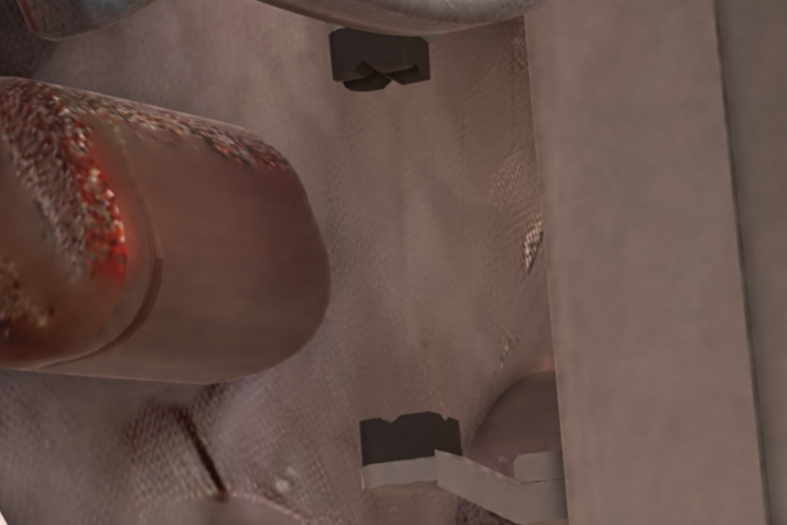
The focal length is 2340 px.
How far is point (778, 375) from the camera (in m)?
0.445
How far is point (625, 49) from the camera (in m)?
0.463
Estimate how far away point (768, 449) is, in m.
0.445
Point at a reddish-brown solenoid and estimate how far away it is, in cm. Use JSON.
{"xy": [114, 220], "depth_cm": 45.8}
